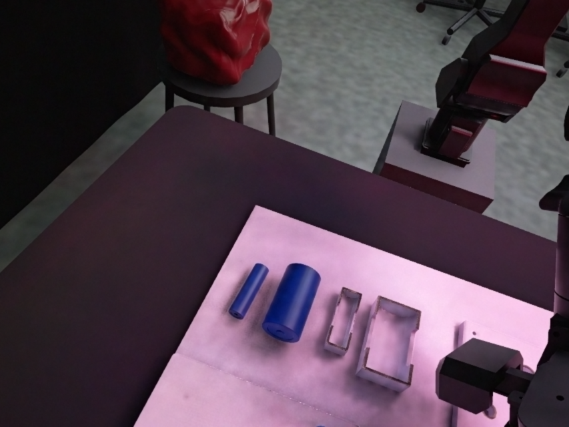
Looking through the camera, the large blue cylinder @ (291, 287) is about 32.4 centimeters away.
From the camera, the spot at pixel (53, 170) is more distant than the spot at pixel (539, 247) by 88.2 centimeters.
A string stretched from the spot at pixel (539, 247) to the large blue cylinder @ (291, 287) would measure 30.2 centimeters.
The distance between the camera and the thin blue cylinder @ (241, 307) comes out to 32.8 centimeters.
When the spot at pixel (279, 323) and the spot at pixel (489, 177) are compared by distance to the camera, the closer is the spot at pixel (279, 323).
